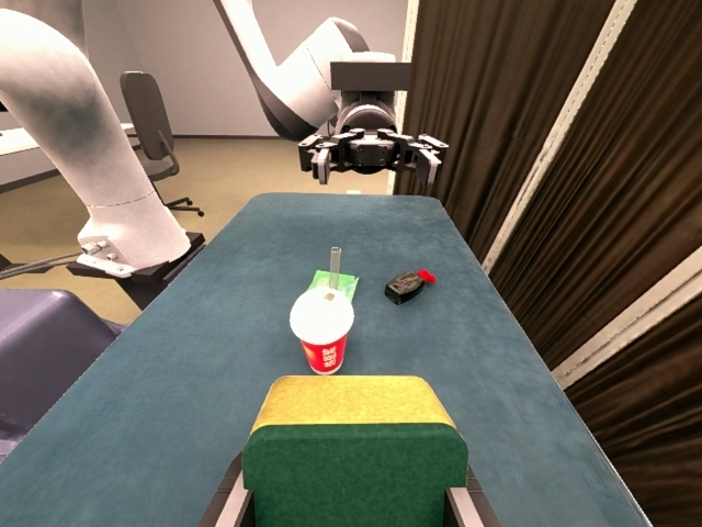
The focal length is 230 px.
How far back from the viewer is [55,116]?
0.309 meters

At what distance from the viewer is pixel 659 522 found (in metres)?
0.492

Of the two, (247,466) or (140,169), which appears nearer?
(247,466)

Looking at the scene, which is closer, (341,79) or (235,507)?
(235,507)

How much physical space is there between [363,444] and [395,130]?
301mm

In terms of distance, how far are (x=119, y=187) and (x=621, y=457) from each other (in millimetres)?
1266

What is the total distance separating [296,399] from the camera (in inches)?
3.32

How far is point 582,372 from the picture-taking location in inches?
25.51

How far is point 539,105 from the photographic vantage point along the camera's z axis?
2.283 ft

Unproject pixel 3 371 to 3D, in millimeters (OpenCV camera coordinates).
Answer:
(-543, 169, 354)

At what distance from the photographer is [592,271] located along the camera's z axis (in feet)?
2.055

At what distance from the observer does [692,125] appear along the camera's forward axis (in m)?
0.446

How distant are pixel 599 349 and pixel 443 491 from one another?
0.842 m

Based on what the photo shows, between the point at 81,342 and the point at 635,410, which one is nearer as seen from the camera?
the point at 81,342

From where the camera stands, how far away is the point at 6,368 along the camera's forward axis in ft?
1.169

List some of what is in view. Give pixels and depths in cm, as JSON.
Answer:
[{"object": "long thin tube", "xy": [336, 258], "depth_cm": 26.1}, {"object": "black bottle", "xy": [408, 282], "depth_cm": 44.9}]

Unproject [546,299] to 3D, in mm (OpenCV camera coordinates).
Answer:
(666, 121, 771)

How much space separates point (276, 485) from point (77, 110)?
514mm
